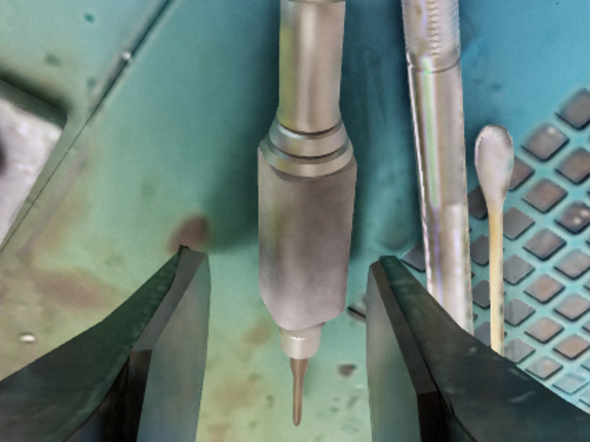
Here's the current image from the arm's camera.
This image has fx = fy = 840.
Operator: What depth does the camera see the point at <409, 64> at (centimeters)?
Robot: ~12.7 centimetres
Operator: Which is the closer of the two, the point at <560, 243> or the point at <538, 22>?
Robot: the point at <538, 22>
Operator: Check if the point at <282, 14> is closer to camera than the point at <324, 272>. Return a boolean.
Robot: true
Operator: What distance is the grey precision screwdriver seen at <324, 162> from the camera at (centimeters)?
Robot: ~12.7 centimetres
